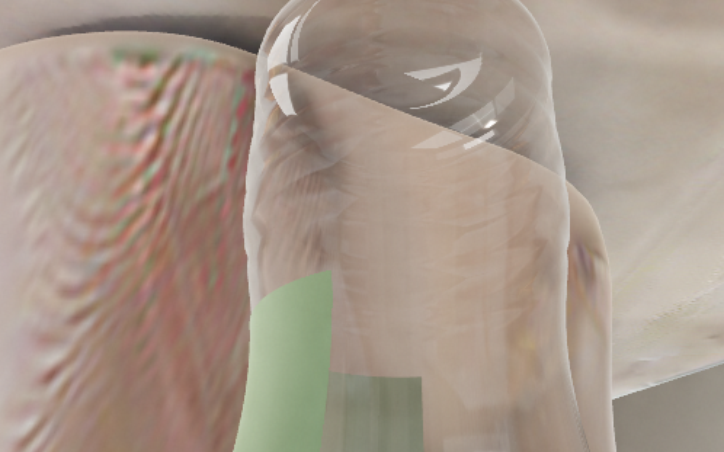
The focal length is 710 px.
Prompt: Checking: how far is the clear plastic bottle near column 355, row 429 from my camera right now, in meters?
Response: 0.090 m.

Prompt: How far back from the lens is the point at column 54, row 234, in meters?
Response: 0.175 m.

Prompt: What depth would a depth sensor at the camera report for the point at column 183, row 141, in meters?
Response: 0.191 m.

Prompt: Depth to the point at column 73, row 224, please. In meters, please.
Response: 0.176 m.

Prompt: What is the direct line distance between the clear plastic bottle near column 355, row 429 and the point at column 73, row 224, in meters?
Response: 0.113 m.

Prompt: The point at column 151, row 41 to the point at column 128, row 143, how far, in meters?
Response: 0.034 m.

